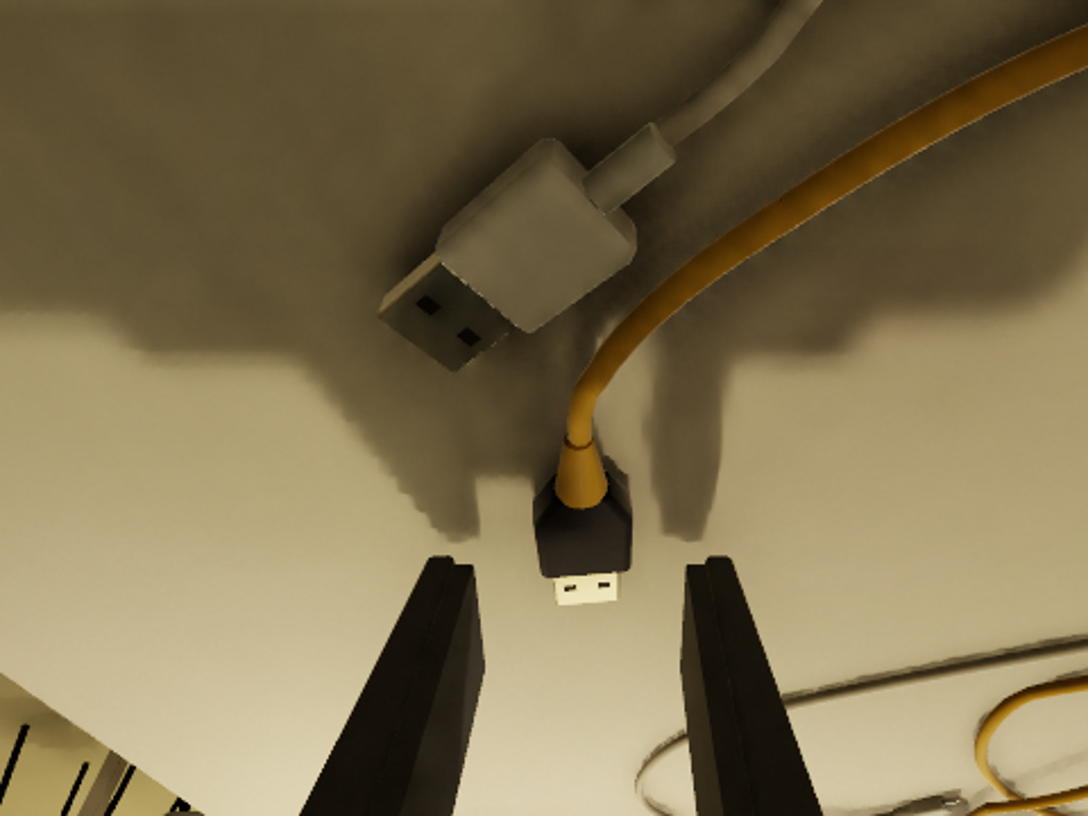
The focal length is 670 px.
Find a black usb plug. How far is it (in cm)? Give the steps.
Position in the image: (592, 545)
Endpoints: (532, 519), (631, 519)
Span in the image = 631 − 532 = 99 px
Actual span ≈ 1.6 cm
Distance = focal length × actual span ÷ span in the image = 670 × 1.6 ÷ 99 = 10.8 cm
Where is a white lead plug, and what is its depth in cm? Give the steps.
Position in the image: (477, 266)
Endpoints: (486, 188), (582, 295)
Span in the image = √((582 − 486)² + (295 − 188)²) = 144 px
Actual span ≈ 1.5 cm
Distance = focal length × actual span ÷ span in the image = 670 × 1.5 ÷ 144 = 7.0 cm
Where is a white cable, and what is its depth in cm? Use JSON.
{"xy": [1016, 658], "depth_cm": 15.3}
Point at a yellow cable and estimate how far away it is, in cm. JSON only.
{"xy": [880, 146], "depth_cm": 6.1}
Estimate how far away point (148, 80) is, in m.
0.065
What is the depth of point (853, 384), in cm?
9.4
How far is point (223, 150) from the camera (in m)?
0.070
